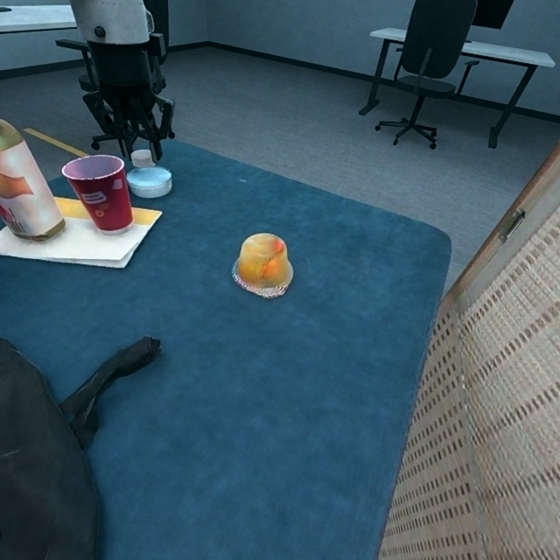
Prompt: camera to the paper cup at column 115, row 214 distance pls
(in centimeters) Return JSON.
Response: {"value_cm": 44.5}

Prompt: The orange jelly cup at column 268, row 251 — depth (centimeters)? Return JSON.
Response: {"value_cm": 40.7}

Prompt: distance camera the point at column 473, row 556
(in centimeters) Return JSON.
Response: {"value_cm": 45.8}

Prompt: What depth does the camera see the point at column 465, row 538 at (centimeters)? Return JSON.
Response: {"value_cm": 47.3}

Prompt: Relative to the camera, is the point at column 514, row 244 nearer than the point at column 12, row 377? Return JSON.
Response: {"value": false}

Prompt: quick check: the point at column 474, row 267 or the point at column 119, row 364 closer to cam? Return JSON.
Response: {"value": "point at column 119, row 364"}

